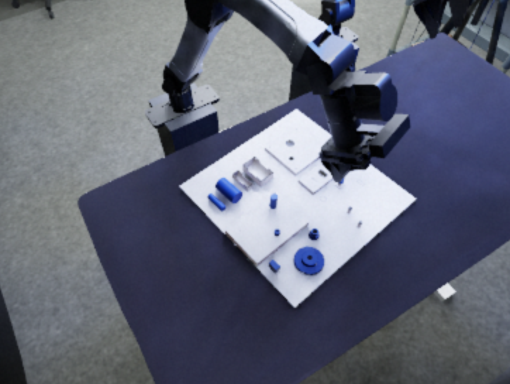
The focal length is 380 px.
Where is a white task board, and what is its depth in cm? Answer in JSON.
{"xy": [343, 233], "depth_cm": 80.6}
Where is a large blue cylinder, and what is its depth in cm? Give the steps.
Pixel: (226, 191)
Opposite edges: (218, 180), (239, 199)
Apparent size = sqrt((239 - 218)^2 + (199 - 180)^2) = 28 px
Physical size: about 6.4 cm
Depth = focal length * physical size / apparent size = 380 * 6.4 / 28 = 86.9 cm
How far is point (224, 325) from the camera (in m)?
0.72
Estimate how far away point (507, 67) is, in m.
1.77
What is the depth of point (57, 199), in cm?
204.3
